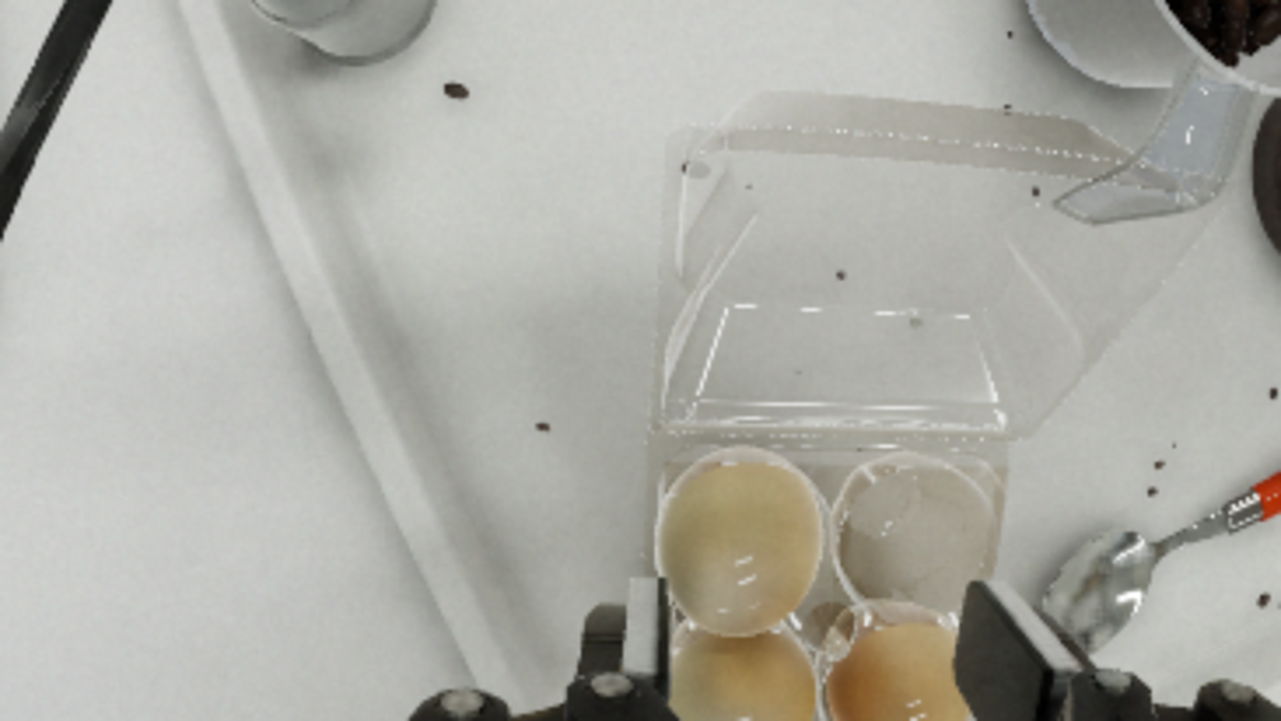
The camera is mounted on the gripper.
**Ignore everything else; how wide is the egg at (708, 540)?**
4.2 centimetres

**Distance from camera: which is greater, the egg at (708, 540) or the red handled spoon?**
the red handled spoon

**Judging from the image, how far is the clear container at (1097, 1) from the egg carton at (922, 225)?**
8.1 centimetres

